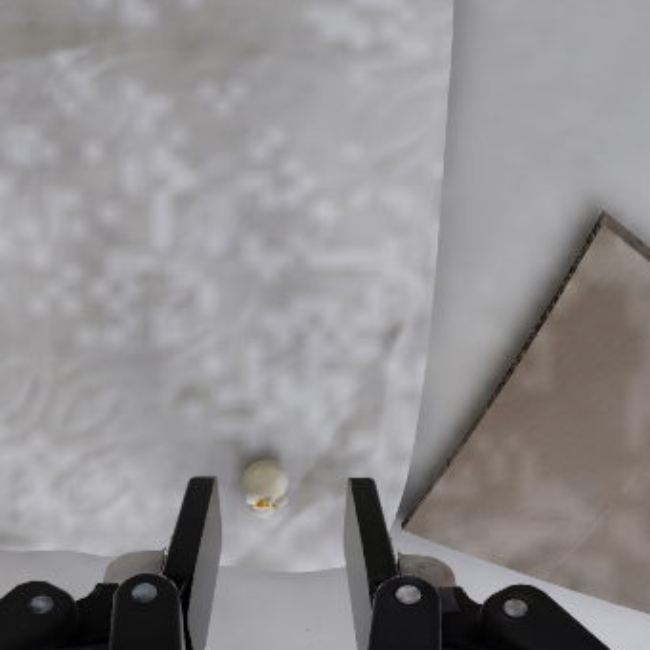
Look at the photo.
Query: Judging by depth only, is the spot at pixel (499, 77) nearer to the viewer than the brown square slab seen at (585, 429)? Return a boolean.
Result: true
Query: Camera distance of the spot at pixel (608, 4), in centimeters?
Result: 12
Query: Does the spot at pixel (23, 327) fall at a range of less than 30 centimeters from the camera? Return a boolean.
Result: true
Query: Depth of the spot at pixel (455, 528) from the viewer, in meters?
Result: 0.16
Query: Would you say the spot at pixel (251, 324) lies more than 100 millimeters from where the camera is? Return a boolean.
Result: true
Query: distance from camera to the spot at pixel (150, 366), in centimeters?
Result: 14
